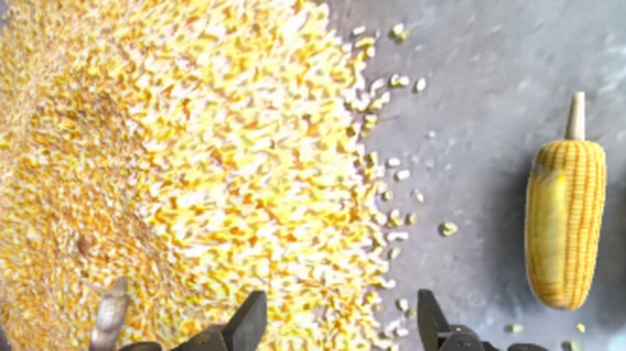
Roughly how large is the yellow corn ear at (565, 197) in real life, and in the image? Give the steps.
Real size ≈ 19.5 cm
Opposite edges: (559, 311), (570, 105)
Apparent size = √((570 - 559)² + (311 - 105)²) = 206 px
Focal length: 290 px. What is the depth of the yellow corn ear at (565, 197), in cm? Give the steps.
Depth = focal length × real size / apparent size = 290 × 19.5 / 206 = 27.5 cm
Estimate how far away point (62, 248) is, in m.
0.452
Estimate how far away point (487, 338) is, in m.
0.340
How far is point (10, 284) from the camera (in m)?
0.504
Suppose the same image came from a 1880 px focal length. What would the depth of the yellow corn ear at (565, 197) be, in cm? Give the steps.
Depth = focal length × real size / apparent size = 1880 × 19.5 / 206 = 178.0 cm
